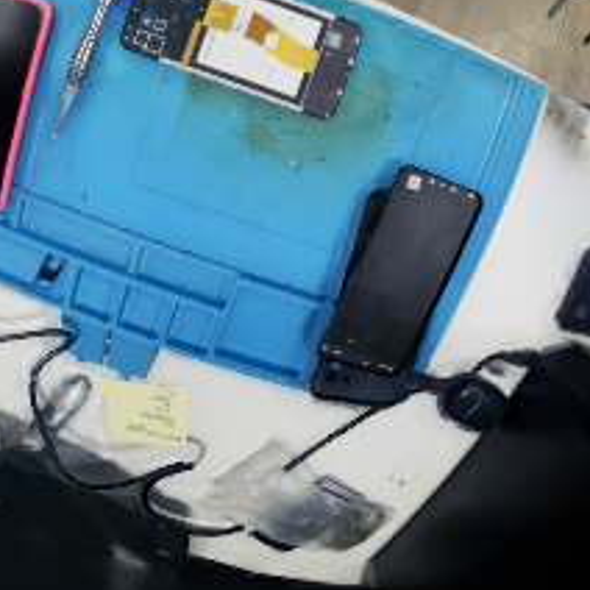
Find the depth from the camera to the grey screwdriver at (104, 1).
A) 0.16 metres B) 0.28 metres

B

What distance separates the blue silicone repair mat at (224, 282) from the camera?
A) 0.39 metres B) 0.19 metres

A

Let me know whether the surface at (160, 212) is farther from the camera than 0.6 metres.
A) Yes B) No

B

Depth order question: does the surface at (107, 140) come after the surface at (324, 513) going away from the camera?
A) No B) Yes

A

